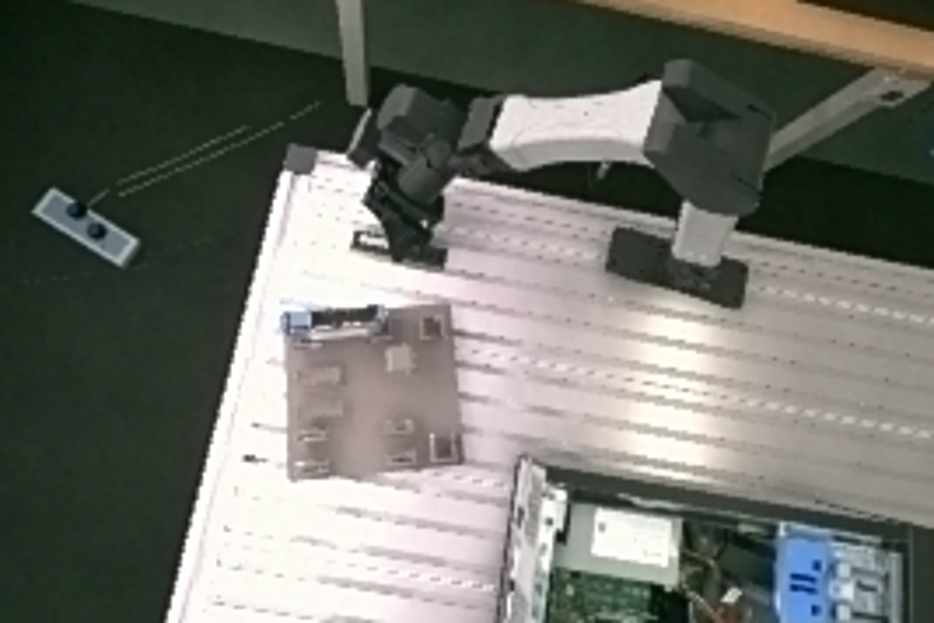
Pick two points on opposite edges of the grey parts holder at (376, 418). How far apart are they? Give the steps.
Physical size ≈ 22.0 cm
Edge pixels: (287, 399), (457, 384)
Size in the image = √((457 - 287)² + (399 - 384)²) = 171 px
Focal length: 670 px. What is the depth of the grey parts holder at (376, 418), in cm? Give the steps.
Depth = focal length × physical size / size in the image = 670 × 22.0 / 171 = 86.2 cm
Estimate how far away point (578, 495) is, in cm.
71.4
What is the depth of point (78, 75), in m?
1.774
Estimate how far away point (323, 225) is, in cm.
93.1
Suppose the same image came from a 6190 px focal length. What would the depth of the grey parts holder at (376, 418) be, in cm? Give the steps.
Depth = focal length × physical size / size in the image = 6190 × 22.0 / 171 = 796.4 cm
